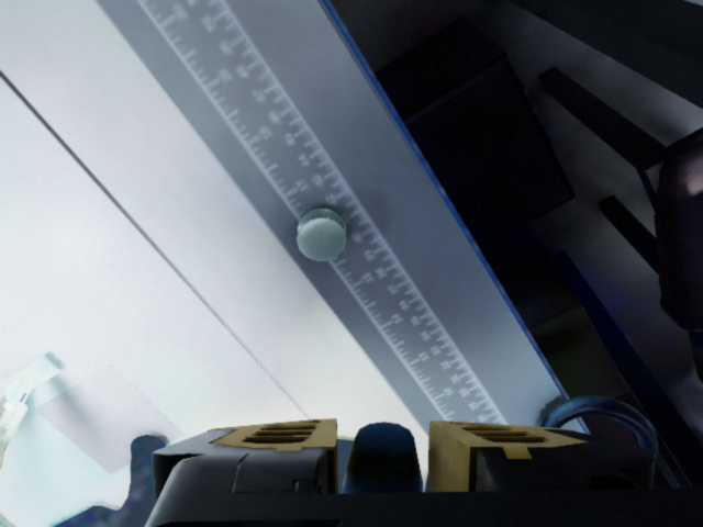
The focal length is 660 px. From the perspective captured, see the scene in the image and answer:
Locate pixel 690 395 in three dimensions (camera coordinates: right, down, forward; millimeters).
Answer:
(656, 256, 1276)

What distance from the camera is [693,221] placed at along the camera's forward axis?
1.931ft

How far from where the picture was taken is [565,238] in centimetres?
109.1

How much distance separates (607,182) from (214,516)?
42.21 inches

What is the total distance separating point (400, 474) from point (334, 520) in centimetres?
8.5

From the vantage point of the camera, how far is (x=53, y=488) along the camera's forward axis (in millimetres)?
334

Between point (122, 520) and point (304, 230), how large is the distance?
0.20 metres

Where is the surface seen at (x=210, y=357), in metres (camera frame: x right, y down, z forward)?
(-0.064, 0.043, 0.299)

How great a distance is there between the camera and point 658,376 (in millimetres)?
1248

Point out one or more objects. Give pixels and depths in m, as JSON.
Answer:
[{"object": "grey-green bobbin", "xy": [320, 226], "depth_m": 0.258}, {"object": "dark blue handled scissors", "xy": [584, 405], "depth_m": 0.311}]

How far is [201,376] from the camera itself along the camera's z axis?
304 mm

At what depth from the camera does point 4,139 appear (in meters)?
0.25

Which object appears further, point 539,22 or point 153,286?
point 539,22

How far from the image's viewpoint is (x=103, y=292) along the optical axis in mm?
280

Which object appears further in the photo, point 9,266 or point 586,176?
point 586,176

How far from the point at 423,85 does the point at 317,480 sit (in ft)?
2.42

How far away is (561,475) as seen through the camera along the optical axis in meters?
0.09

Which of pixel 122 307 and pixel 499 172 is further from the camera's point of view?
pixel 499 172
